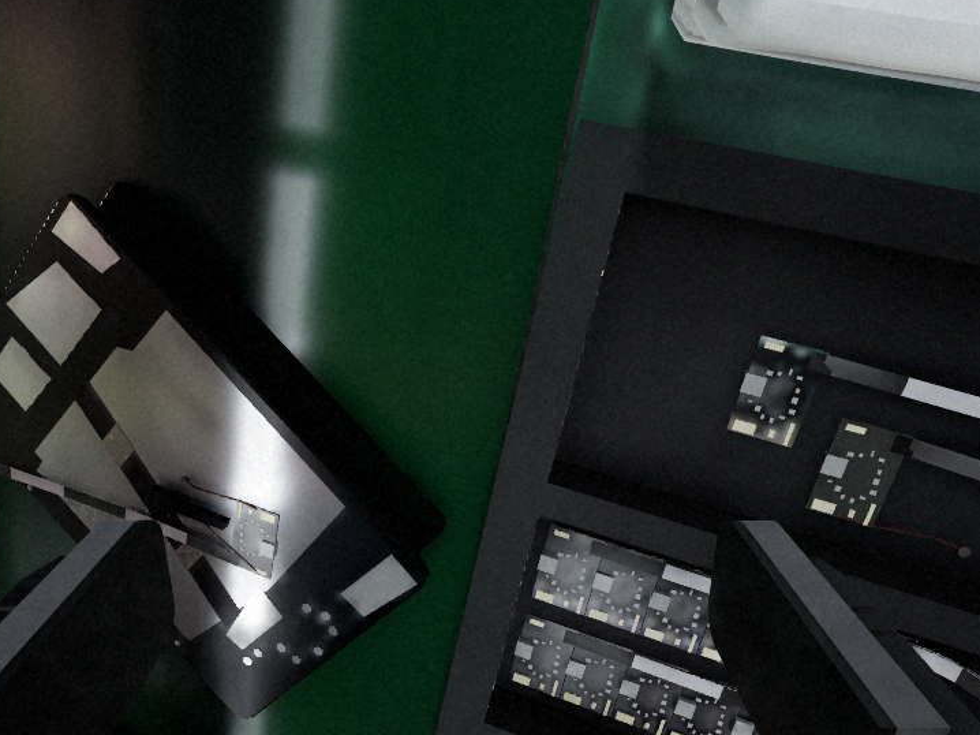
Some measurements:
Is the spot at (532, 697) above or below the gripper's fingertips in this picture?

The spot at (532, 697) appears below the gripper's fingertips in the picture.

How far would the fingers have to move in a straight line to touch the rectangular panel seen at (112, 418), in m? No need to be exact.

That's about 0.26 m.

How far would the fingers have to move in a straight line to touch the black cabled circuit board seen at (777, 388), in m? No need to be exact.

That's about 0.16 m.

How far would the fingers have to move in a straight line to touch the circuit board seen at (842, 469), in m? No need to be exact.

That's about 0.17 m.

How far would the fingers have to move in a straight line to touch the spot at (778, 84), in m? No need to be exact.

That's about 0.19 m.

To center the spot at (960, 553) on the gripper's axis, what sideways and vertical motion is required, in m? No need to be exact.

The sideways and vertical offset from the gripper's axis to the spot at (960, 553) is 0.17 m right and 0.07 m down.

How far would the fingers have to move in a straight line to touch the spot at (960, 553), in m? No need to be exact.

That's about 0.21 m.

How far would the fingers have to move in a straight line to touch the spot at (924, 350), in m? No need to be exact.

That's about 0.18 m.

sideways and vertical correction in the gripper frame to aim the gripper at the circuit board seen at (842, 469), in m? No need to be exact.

The gripper should go 0.13 m right and 0.04 m down.

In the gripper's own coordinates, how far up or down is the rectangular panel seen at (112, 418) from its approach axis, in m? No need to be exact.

You'd move 0.06 m down.

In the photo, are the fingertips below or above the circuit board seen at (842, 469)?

The fingertips appear below the circuit board seen at (842, 469) in the photo.

